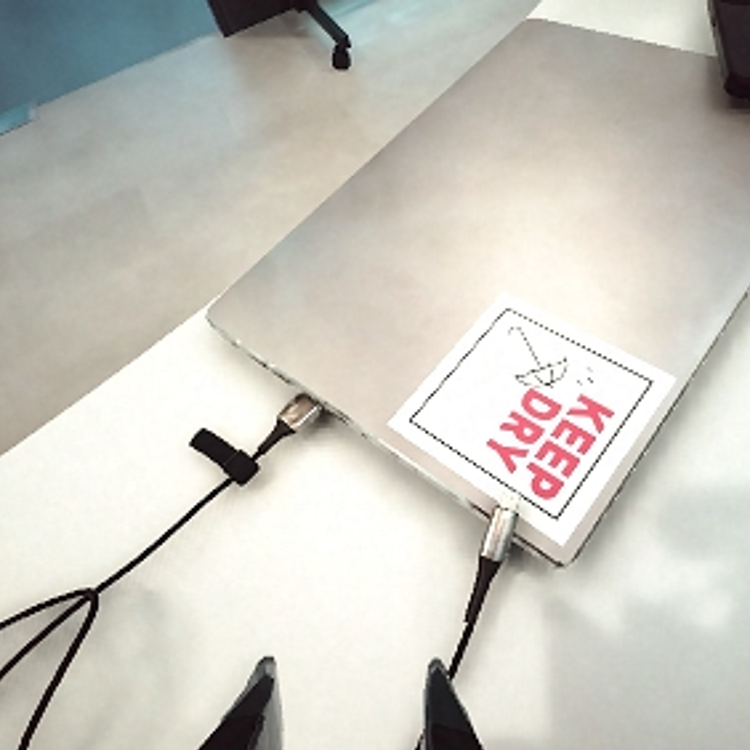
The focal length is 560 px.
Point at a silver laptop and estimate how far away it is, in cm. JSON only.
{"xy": [525, 203], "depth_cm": 30.9}
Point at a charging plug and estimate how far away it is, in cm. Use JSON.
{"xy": [496, 549], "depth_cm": 21.1}
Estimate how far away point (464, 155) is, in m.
0.339
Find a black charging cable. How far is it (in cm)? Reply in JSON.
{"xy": [224, 456], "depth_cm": 27.6}
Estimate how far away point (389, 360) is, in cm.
26.9
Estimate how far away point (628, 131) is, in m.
0.326
